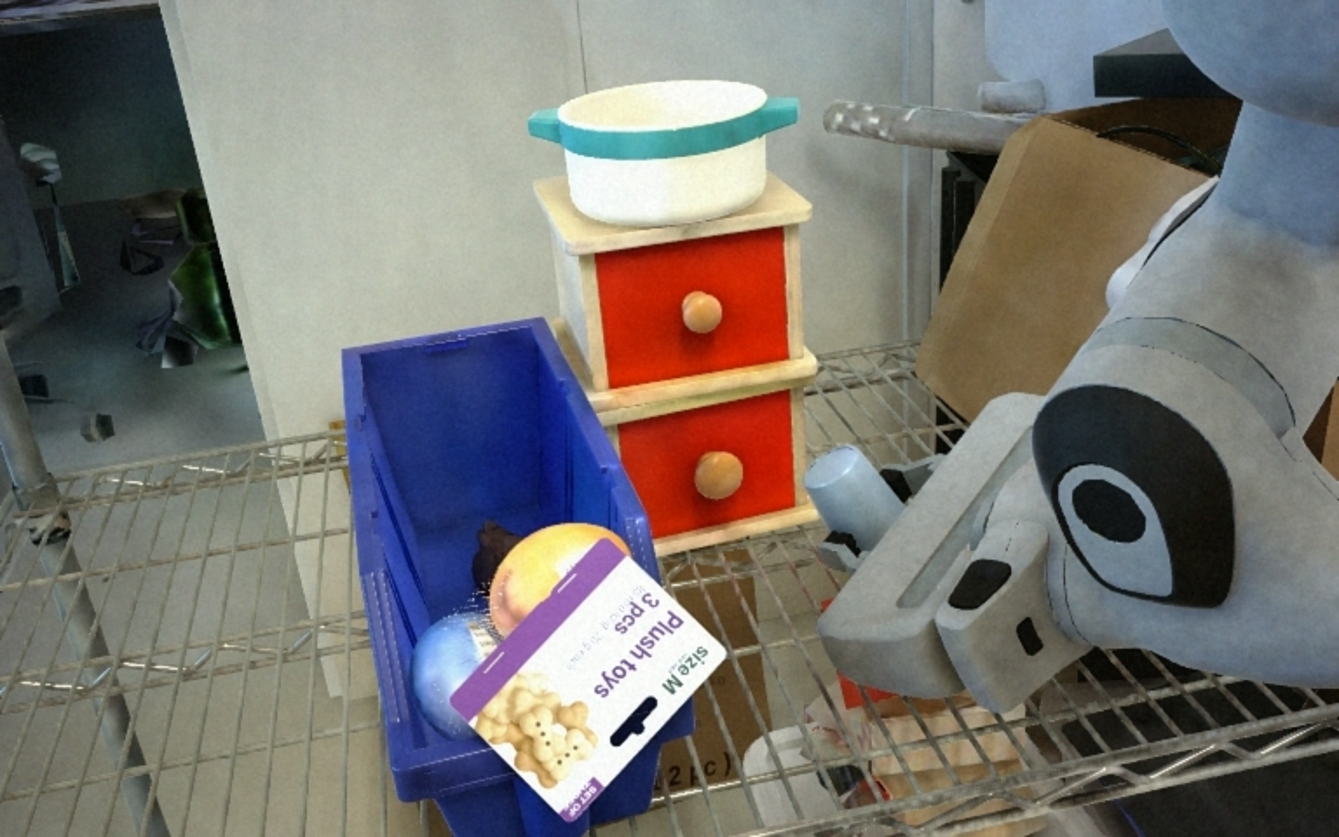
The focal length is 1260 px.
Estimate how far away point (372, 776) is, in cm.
173.0
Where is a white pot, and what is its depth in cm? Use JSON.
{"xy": [635, 163], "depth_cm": 71.2}
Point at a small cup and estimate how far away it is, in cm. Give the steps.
Position in the image: (842, 468)
Edges: (823, 521), (880, 476)
Size in the image = sqrt((880 - 823)^2 + (521 - 476)^2) = 73 px
Actual size ≈ 4.2 cm
Depth = focal length * actual size / size in the image = 1260 * 4.2 / 73 = 72.5 cm
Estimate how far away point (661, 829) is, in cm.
159.6
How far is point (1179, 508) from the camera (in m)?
0.491
